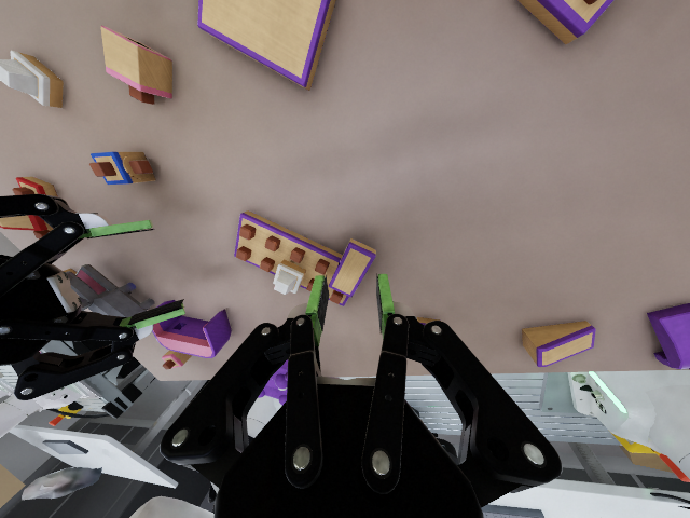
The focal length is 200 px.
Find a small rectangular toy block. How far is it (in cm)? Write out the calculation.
Location: (355, 258)
Edge pixels: (339, 262), (365, 275)
Apparent size = sqrt((365 - 339)**2 + (275 - 262)**2) = 29 px
True size ~ 3.2 cm
Depth = focal length * true size / apparent size = 200 * 3.2 / 29 = 22.1 cm
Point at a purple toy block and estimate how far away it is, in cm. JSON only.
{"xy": [195, 330], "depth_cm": 34.1}
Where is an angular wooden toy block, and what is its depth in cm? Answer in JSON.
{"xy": [153, 76], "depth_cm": 17.9}
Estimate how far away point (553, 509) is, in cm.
53.3
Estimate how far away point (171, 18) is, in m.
0.174
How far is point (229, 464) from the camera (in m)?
0.074
